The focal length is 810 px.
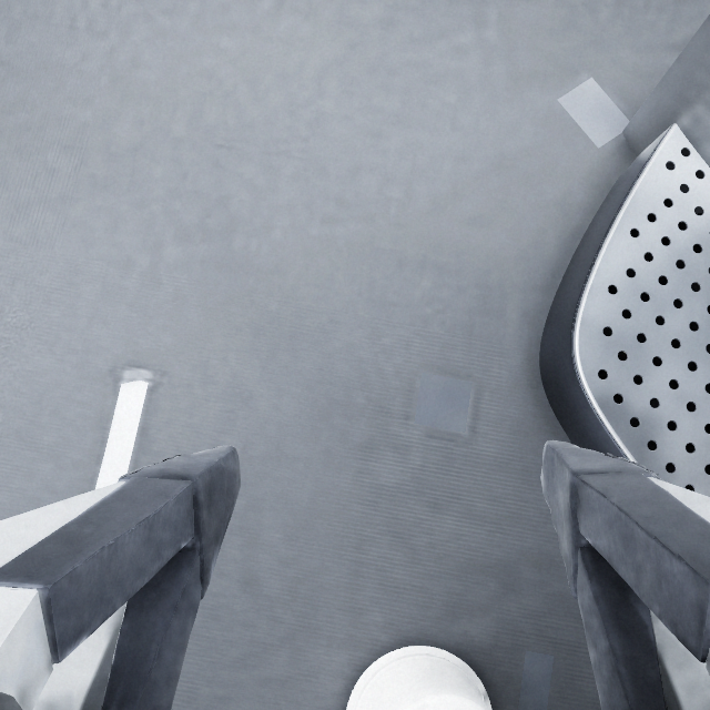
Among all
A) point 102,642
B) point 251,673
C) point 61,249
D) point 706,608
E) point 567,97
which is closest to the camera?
point 706,608

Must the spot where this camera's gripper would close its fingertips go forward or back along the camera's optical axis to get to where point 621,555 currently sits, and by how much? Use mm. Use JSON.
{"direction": "back", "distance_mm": 48}

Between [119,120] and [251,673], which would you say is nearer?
[251,673]

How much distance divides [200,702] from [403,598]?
0.248 ft

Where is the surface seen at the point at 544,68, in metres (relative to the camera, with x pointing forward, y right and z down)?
(0.327, 0.076, -0.115)

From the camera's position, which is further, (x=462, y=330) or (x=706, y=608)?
(x=462, y=330)

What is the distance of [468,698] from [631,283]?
0.14 m

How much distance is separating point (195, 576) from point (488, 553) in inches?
6.61

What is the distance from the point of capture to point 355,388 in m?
0.29

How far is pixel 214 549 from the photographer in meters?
0.15

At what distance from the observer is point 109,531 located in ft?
0.35

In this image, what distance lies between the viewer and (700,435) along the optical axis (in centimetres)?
26.7

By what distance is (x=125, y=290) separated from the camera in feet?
0.96

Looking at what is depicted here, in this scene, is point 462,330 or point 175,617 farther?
point 462,330

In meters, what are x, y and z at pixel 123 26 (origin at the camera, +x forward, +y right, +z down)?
(0.314, -0.090, -0.127)

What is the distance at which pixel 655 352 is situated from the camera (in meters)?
0.27

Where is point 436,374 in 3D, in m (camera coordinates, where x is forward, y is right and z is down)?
(0.298, 0.030, 0.007)

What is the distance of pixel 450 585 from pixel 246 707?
0.262ft

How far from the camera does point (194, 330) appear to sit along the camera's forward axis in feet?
0.96

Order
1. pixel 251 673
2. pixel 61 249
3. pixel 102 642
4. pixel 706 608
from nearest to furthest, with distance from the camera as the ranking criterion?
pixel 706 608 → pixel 102 642 → pixel 251 673 → pixel 61 249

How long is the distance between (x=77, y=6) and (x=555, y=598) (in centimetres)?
28.5

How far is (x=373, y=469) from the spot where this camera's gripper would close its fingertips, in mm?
128

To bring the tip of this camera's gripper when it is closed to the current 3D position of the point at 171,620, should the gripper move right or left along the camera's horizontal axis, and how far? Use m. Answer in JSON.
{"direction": "left", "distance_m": 0.036}

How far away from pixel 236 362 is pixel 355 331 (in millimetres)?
45

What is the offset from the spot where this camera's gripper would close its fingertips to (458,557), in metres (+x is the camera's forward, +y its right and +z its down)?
(0.122, 0.030, 0.051)

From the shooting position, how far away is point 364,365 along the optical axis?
29.6 cm

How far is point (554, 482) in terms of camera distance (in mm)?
151
